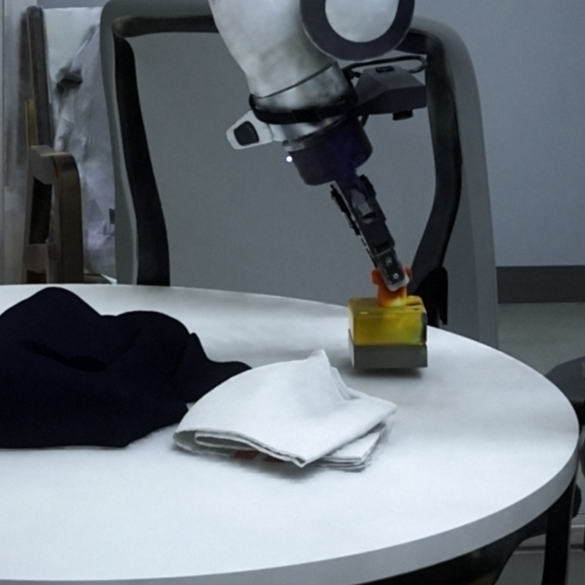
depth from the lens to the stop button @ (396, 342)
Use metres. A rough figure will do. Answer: 2.1
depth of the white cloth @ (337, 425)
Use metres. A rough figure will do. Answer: 1.9
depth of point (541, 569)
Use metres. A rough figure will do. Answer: 3.7
